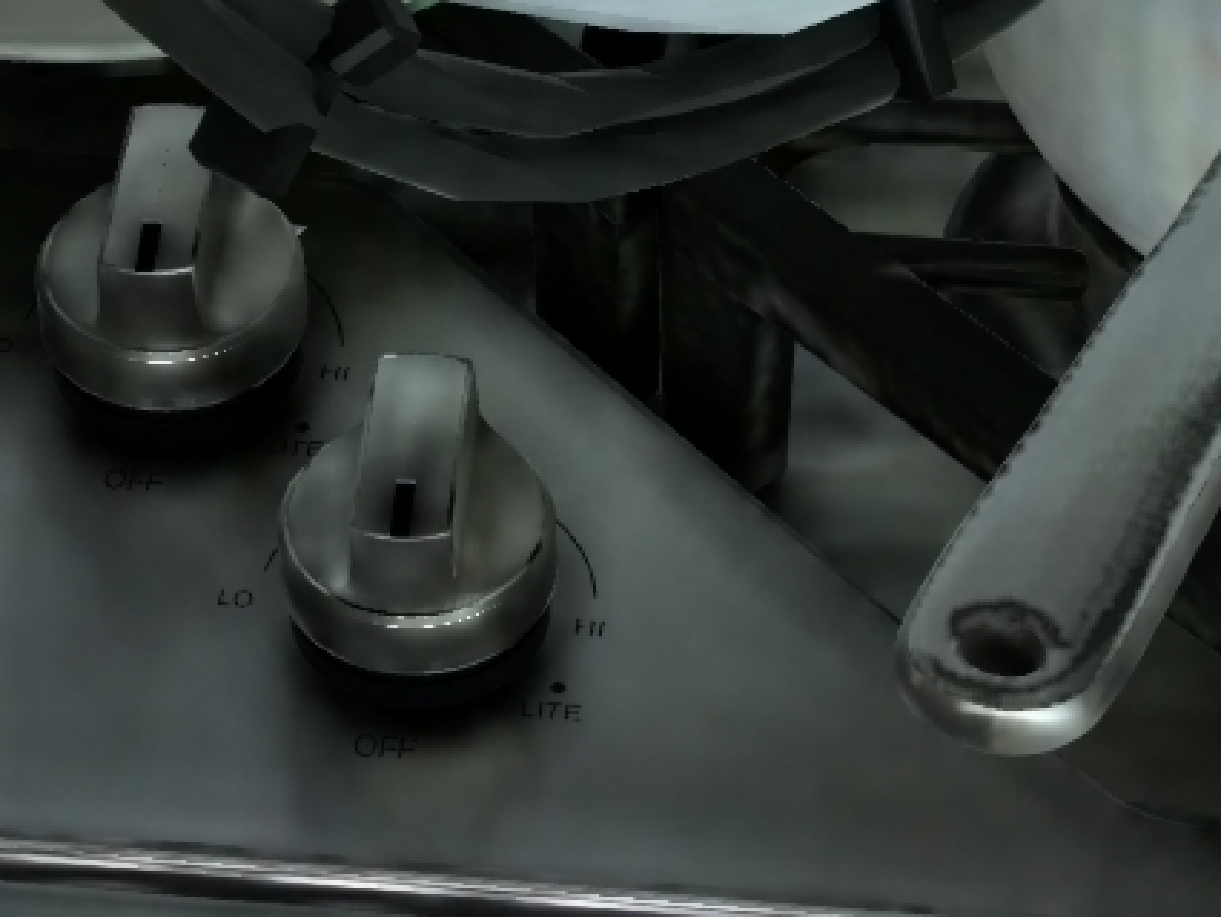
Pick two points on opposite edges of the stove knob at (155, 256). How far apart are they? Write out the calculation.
Physical size ≈ 4.3 cm
Endpoints: (74, 203), (295, 348)
Size in pixels = sqrt((295 - 74)^2 + (348 - 203)^2) = 264 px
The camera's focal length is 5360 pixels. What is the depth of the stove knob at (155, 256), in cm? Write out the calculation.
Distance from the camera = focal length * physical size / size in pixels = 5360 * 4.3 / 264 = 87.3 cm
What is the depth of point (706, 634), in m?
0.83
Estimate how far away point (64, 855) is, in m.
0.79
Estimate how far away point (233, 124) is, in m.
0.37
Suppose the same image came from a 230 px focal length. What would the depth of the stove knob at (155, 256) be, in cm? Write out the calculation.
Distance from the camera = focal length * physical size / size in pixels = 230 * 4.3 / 264 = 3.7 cm
